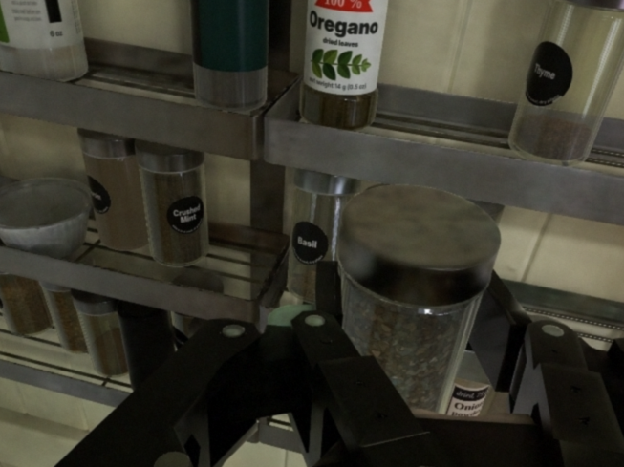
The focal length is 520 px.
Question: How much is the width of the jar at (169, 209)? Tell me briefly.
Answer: 42 millimetres or so.

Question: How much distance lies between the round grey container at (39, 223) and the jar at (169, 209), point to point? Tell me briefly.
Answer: It comes to 133 millimetres.

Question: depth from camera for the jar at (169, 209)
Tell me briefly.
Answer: Approximately 355 millimetres.

